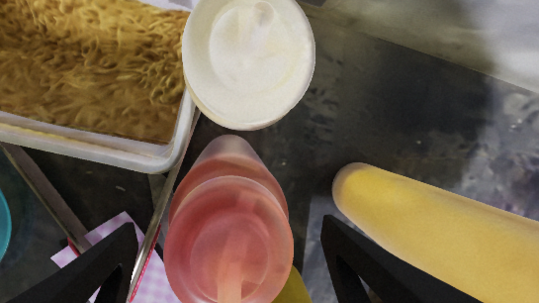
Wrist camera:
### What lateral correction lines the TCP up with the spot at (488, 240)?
Should be 13.7 centimetres right.

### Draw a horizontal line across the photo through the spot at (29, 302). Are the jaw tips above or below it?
In the photo, the jaw tips are above the spot at (29, 302).

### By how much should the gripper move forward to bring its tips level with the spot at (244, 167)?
About 2.8 centimetres along the axis.

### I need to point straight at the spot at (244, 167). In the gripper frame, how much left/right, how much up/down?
It's 0.8 centimetres right and 1.2 centimetres up.

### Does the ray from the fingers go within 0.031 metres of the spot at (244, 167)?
yep

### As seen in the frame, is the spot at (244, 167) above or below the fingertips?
The spot at (244, 167) appears above the fingertips in the frame.

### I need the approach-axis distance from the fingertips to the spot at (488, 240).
Around 1.5 centimetres forward.

